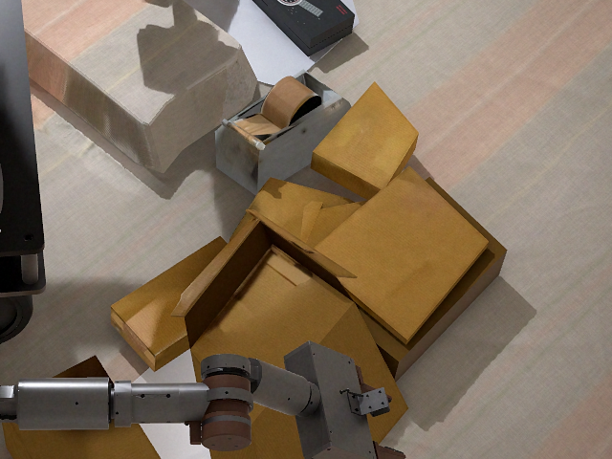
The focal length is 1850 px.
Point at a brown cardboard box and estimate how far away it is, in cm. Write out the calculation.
Pixel: (396, 241)
Endpoints: (357, 210), (447, 295)
Size in the image = sqrt((447 - 357)^2 + (295 - 210)^2) = 124 px
Real size ≈ 18.6 cm
Depth = focal length * real size / size in the image = 1850 * 18.6 / 124 = 277.5 cm
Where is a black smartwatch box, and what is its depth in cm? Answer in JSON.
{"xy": [339, 33], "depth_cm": 295.4}
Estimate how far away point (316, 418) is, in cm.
216.6
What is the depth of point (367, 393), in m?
2.226
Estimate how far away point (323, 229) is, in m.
2.712
